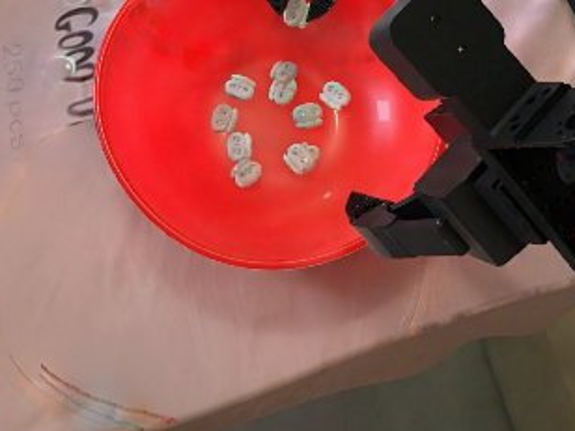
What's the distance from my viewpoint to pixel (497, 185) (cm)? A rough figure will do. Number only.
56
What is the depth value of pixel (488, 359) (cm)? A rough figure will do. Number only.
155
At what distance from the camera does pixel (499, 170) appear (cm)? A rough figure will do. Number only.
55
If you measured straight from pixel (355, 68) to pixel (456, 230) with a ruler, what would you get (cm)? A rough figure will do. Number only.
31
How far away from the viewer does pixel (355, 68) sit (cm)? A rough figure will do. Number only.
87
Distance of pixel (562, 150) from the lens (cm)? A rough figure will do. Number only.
49
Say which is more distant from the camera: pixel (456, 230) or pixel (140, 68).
pixel (140, 68)
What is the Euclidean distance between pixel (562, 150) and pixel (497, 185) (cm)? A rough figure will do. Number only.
7
